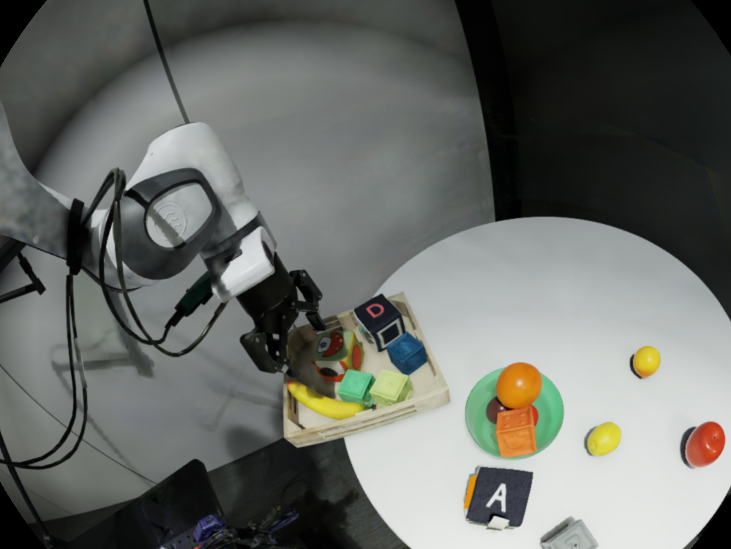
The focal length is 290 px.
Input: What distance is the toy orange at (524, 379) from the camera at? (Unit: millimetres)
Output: 346 mm
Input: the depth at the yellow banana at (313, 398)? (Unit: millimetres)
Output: 515 mm
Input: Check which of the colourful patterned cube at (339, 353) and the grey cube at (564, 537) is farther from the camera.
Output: the colourful patterned cube
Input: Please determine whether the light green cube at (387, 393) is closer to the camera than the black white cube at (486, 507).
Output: no
